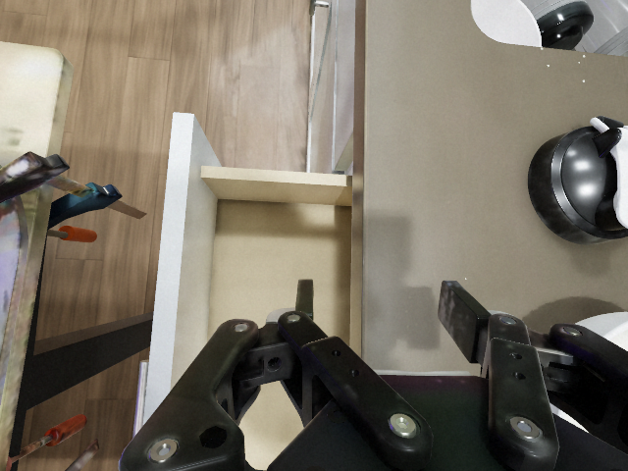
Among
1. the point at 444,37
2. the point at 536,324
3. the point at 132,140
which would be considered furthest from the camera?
the point at 132,140

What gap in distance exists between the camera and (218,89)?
1227 millimetres

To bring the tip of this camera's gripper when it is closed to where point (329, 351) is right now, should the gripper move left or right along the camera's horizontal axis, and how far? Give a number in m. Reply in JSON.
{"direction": "left", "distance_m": 0.027}

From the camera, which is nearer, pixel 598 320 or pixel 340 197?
pixel 598 320

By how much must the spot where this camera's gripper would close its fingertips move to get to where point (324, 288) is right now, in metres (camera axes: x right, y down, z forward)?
(-0.019, 0.038, 0.240)

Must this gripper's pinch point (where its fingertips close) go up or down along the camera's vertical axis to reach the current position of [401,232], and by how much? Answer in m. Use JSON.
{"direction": "up", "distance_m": 0.033}

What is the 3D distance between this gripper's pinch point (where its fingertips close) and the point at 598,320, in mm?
154

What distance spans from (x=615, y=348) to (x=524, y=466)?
6.7cm

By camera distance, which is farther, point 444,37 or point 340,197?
point 340,197

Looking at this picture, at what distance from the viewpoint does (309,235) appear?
416mm

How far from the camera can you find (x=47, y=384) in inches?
16.46

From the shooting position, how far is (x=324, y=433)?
2.86 inches

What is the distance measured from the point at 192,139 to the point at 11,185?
176mm

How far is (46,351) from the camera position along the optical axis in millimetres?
415

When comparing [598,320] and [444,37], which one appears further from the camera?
[444,37]

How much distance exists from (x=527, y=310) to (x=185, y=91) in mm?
1309

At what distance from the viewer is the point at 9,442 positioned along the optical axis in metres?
0.32

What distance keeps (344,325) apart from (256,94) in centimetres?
109.5

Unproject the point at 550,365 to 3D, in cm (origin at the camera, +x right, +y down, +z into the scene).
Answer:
(8.3, 4.5, 11.2)

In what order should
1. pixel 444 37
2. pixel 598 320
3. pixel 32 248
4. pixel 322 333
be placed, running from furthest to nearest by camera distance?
pixel 32 248, pixel 444 37, pixel 598 320, pixel 322 333

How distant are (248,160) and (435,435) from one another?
1.21 metres

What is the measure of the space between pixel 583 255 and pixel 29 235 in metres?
0.52

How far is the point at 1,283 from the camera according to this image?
30.9 cm

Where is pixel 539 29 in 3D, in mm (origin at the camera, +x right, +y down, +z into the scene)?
(291, -266, 414)

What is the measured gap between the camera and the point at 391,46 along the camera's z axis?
0.894ft

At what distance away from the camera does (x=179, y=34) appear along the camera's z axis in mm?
1240

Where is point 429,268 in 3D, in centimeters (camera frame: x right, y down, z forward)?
(9.0, 2.6, 25.0)
